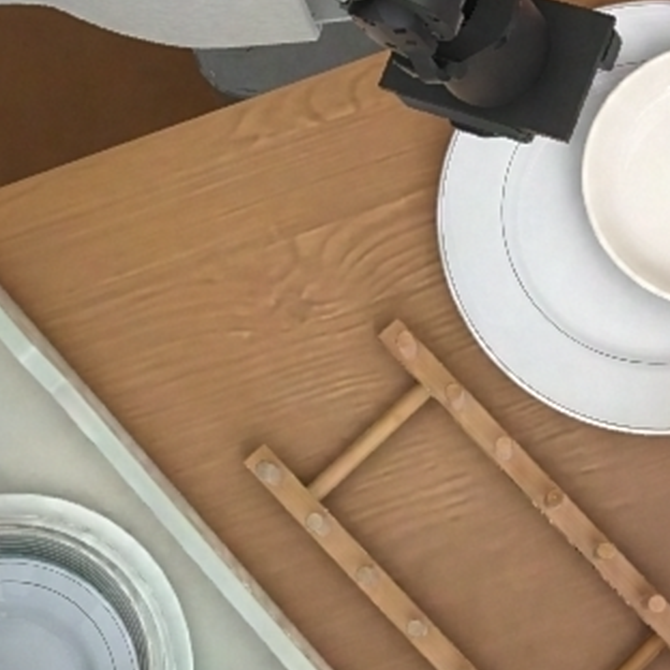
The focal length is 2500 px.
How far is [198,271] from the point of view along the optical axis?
1448 millimetres

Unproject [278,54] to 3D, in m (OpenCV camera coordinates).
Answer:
(-0.047, -0.232, 2.059)

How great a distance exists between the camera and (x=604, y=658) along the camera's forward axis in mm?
1400

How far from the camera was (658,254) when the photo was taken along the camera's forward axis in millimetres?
1409

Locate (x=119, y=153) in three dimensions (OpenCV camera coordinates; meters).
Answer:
(-0.126, -0.106, 1.462)

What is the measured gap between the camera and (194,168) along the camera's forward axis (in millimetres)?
1457

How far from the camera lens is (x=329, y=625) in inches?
55.64

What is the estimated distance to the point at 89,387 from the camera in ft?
4.734

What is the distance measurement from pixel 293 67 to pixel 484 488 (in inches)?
28.27

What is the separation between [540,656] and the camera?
4.601 feet

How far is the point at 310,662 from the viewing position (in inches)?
53.53

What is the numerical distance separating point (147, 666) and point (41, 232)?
0.265m

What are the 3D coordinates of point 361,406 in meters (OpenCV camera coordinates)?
(0.015, 0.041, 1.430)

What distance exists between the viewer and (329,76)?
1.459 meters

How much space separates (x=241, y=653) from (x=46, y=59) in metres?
1.040

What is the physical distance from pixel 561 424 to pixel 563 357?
0.133 ft

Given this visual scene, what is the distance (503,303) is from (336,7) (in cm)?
32.9
